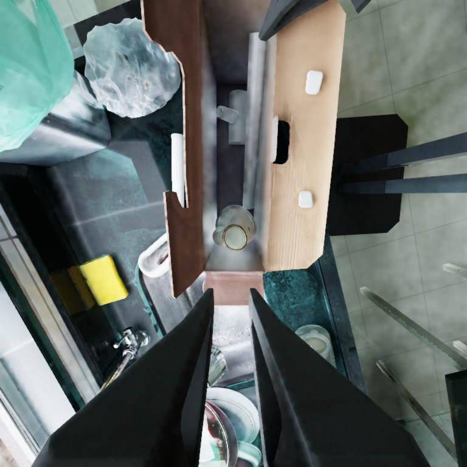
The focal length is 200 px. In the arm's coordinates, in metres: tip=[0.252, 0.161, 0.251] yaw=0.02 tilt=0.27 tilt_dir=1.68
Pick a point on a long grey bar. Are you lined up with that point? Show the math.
Long grey bar: pixel (259, 73)
Where the gripper would land: (234, 234)
Gap right in the picture ≈ 0.035 m
Gap up in the picture ≈ 0.226 m
Picture right, in the arm's axes = (cos(yaw), sin(yaw)) = (cos(0.02), sin(0.02)) = (1.000, 0.020)
Picture up, in the arm's axes = (-sin(yaw), cos(yaw)) = (-0.020, 1.000)
Move = gap right · picture right + gap up · picture up = 0.035 · (1.000, 0.020) + 0.226 · (-0.020, 1.000) = (0.030, 0.227) m
Target = tip + move = (0.252, 0.161) + (0.030, 0.227) = (0.282, 0.388) m
Length of the move = √(0.030² + 0.227²) = 0.229 m
Lined up (within 0.02 m)? 0.229 ≥ 0.02, so no
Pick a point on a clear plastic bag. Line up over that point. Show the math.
Clear plastic bag: pixel (126, 55)
Where the gripper would land: (234, 234)
Gap right in the picture ≈ -0.166 m
Gap up in the picture ≈ 0.261 m
Picture right, in the arm's axes = (cos(yaw), sin(yaw)) = (cos(0.02), sin(0.02)) = (1.000, 0.020)
Picture up, in the arm's axes = (-sin(yaw), cos(yaw)) = (-0.020, 1.000)
Move = gap right · picture right + gap up · picture up = -0.166 · (1.000, 0.020) + 0.261 · (-0.020, 1.000) = (-0.171, 0.258) m
Target = tip + move = (0.252, 0.161) + (-0.171, 0.258) = (0.081, 0.419) m
Length of the move = √((-0.171)² + 0.258²) = 0.310 m
Already lined up (within 0.02 m)? 0.310 ≥ 0.02, so no
